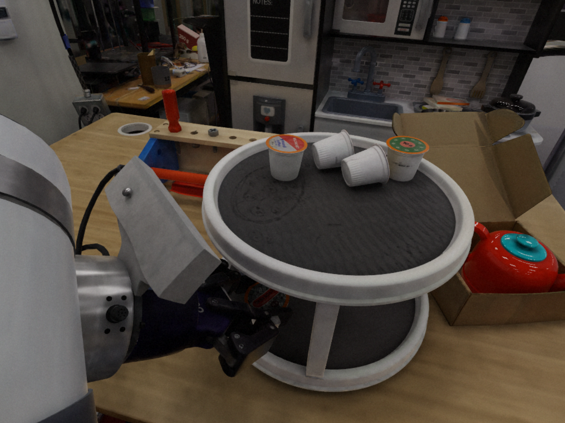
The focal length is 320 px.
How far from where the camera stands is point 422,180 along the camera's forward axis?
0.416 metres

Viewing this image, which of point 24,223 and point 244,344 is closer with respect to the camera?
point 24,223

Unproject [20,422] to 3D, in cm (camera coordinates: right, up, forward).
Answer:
(-6.6, -5.4, 8.2)

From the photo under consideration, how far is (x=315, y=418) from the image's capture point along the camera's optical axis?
353mm

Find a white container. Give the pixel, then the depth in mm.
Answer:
(280, 160), 386 mm

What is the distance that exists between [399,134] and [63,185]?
1.729ft

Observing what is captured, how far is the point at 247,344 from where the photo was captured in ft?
0.878

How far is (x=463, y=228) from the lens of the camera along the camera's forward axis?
1.061ft

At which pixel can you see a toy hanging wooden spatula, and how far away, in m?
(475, 93), 1.110 m

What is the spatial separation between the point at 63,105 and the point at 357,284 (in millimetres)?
1549

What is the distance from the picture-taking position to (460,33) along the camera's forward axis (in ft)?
3.270

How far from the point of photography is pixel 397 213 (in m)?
0.361

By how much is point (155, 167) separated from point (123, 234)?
0.445 m

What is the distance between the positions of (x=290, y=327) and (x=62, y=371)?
338 mm

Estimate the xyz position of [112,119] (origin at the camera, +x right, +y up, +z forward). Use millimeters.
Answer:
(-516, 281, 988)

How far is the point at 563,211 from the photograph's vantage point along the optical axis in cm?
68.5

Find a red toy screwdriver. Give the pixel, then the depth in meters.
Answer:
[173,108], 0.614 meters

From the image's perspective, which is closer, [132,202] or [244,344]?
[132,202]

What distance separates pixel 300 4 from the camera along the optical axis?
877mm

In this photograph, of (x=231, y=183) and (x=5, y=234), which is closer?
(x=5, y=234)
